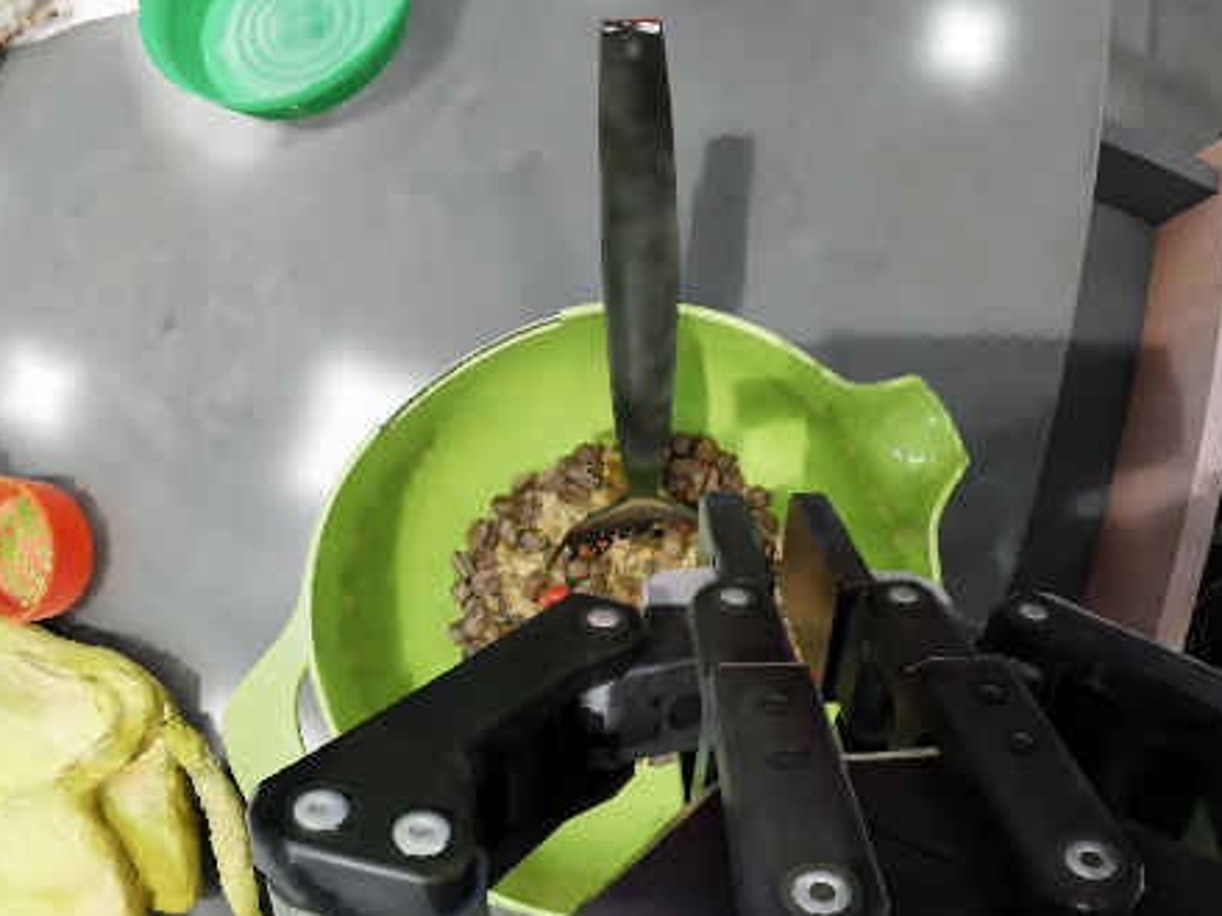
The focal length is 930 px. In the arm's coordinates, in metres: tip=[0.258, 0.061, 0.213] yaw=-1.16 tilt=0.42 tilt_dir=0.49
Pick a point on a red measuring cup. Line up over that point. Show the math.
Red measuring cup: pixel (40, 569)
Spot straight below the gripper: (688, 520)
Gap right in the image ~ -0.267 m
Gap up in the image ~ -0.041 m
Image right, in the arm's axes = (cos(yaw), sin(yaw)) = (cos(-1.16), sin(-1.16)) = (0.399, -0.917)
Image up, in the arm's axes = (-sin(yaw), cos(yaw)) = (0.917, 0.399)
Move = gap right * image right + gap up * image up = -0.267 * (0.399, -0.917) + (-0.041) * (0.917, 0.399) = (-0.144, 0.228) m
New position = tip + move = (0.258, 0.061) + (-0.144, 0.228) = (0.114, 0.289) m
Length of the move = sqrt((-0.144)**2 + 0.228**2) = 0.270 m
Lined up already (within 0.02 m)? 0.270 >= 0.02, so no
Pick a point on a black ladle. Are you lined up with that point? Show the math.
Black ladle: pixel (647, 327)
Spot straight below the gripper: (688, 520)
Gap right in the image ~ -0.020 m
Gap up in the image ~ 0.055 m
Image right, in the arm's axes = (cos(yaw), sin(yaw)) = (cos(-1.16), sin(-1.16)) = (0.399, -0.917)
Image up, in the arm's axes = (-sin(yaw), cos(yaw)) = (0.917, 0.399)
Move = gap right * image right + gap up * image up = -0.020 * (0.399, -0.917) + 0.055 * (0.917, 0.399) = (0.042, 0.040) m
New position = tip + move = (0.258, 0.061) + (0.042, 0.040) = (0.300, 0.101) m
Length of the move = sqrt(0.042**2 + 0.040**2) = 0.058 m
Lined up (within 0.02 m)? 0.058 >= 0.02, so no
